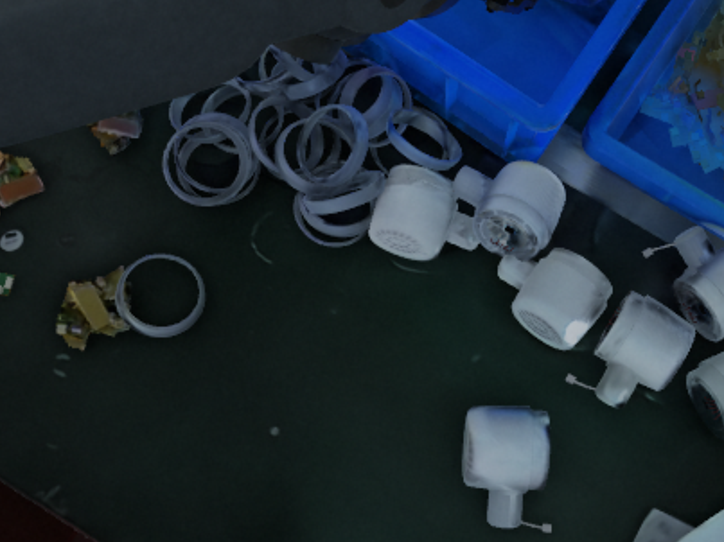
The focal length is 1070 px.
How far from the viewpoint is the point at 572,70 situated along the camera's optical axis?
0.72 metres

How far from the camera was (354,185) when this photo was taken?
2.694 ft

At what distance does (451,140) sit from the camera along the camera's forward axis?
82.4 cm

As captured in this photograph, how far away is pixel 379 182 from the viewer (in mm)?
777

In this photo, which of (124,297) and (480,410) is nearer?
(480,410)

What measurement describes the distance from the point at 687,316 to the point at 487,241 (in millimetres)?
165

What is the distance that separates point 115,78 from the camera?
17.23 inches

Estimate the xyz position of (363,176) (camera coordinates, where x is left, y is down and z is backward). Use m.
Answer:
(-0.002, -0.072, -0.817)

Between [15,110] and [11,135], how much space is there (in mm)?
13

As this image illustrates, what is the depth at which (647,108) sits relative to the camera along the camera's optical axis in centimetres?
82.4

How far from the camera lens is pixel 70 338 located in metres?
0.79

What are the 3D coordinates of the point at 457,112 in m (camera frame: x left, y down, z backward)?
(-0.073, -0.123, -0.820)

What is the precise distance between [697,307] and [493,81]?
23.2cm

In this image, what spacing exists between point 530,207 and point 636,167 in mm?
83

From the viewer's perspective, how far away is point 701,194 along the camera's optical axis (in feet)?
2.46
